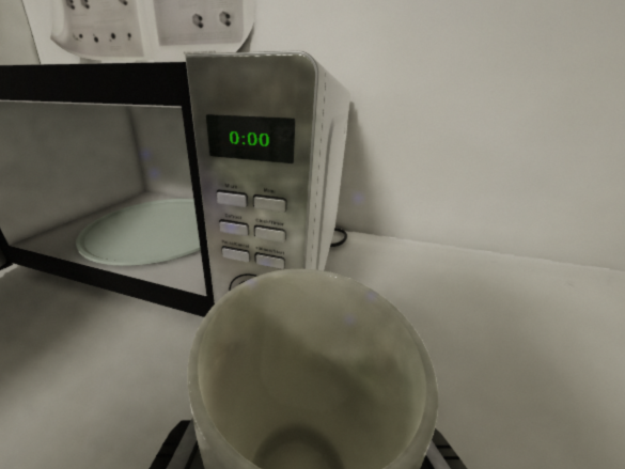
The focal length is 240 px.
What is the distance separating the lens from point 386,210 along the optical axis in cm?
46.7

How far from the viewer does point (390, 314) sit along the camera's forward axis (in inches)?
3.73

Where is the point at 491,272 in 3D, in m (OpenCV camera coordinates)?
(0.266, 0.051, 0.415)

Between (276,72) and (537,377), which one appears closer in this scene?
(276,72)

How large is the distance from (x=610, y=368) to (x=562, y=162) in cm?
26.5

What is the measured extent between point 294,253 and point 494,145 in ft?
1.281

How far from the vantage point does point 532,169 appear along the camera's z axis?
0.399 meters

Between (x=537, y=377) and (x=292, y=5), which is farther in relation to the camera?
(x=292, y=5)

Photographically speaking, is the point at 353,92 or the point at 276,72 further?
the point at 353,92

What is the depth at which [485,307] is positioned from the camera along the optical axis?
0.347 meters

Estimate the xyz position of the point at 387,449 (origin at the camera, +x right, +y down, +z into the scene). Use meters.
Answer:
(0.024, 0.073, 0.098)

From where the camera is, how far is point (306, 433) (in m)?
0.143

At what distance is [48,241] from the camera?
0.294 meters

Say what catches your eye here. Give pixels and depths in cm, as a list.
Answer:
- glass turntable plate [106, 235]: 31.3 cm
- white mug [292, 423]: 14.2 cm

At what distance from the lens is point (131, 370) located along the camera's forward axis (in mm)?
223

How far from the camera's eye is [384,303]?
0.097 metres

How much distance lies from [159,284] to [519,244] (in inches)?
21.61

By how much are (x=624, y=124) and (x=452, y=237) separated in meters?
0.248
